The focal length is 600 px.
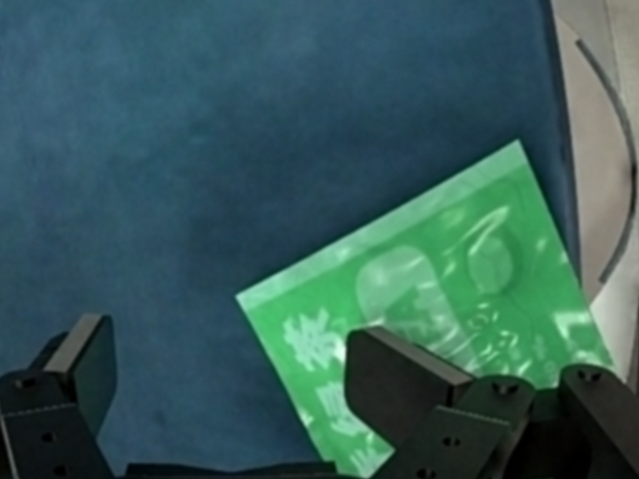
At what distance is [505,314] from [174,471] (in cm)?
7.9

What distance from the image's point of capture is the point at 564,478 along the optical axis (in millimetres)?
107

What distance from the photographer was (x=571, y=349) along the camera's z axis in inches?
4.91

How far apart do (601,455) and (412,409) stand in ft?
0.136

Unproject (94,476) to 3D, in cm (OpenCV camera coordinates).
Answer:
(-2.7, 3.0, 6.8)

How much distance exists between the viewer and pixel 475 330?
0.435 feet

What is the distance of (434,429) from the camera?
0.083 meters

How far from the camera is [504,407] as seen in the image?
9.9 centimetres

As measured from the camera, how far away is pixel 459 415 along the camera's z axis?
8.7cm

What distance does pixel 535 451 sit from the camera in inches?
4.10

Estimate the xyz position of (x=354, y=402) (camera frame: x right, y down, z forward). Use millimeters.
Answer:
(9, 39, 141)

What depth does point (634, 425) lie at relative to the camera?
3.51 inches

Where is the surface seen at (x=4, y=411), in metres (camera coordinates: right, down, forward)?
(-0.052, 0.030, 0.089)

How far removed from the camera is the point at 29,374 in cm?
10.1
